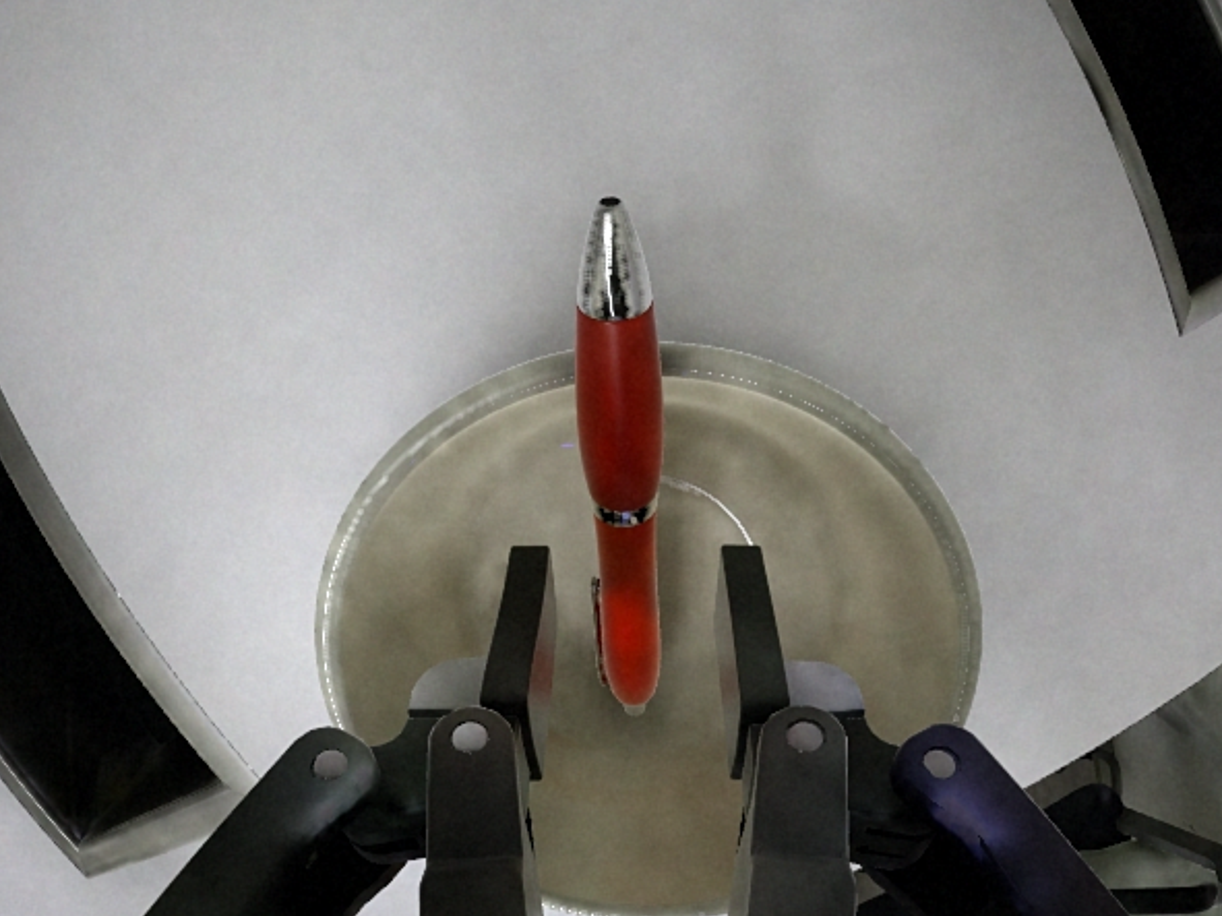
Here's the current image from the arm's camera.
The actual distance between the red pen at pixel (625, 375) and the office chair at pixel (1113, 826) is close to 91.2 cm.
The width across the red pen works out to 1.3 cm.
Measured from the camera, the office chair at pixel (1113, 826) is 68.0 cm away.
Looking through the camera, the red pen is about 9.6 cm away.
